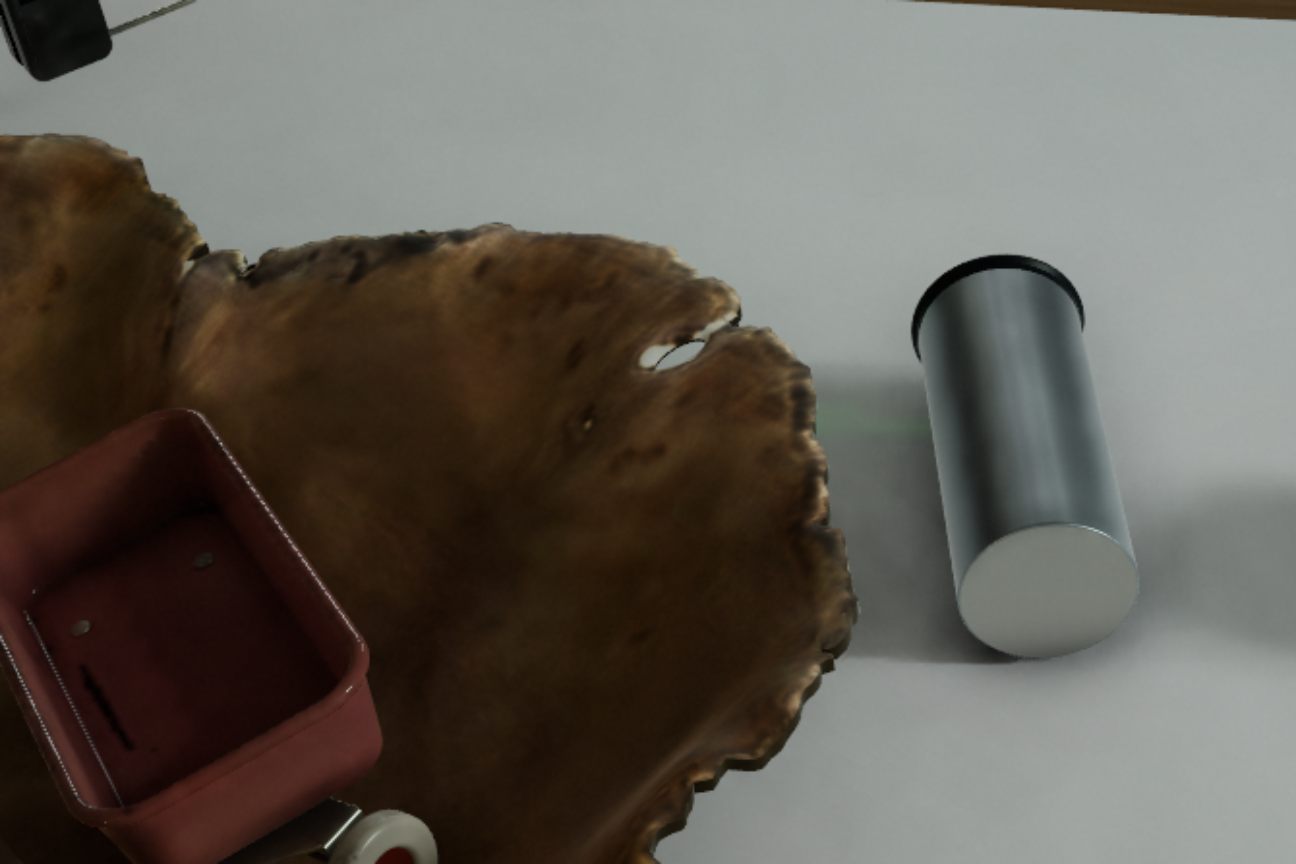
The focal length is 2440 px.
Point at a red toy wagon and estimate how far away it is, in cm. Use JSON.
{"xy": [126, 646], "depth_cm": 42.3}
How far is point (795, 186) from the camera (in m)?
0.582
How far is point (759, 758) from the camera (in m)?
0.359
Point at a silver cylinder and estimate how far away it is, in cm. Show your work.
Position in the image: (1018, 424)
Edge pixels: (938, 472), (1106, 439)
Apparent size = sqrt((1106 - 938)^2 + (472 - 439)^2) = 171 px
Actual size ≈ 3.2 cm
Distance = focal length * actual size / apparent size = 2440 * 3.2 / 171 = 45.7 cm
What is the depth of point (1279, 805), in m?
0.412
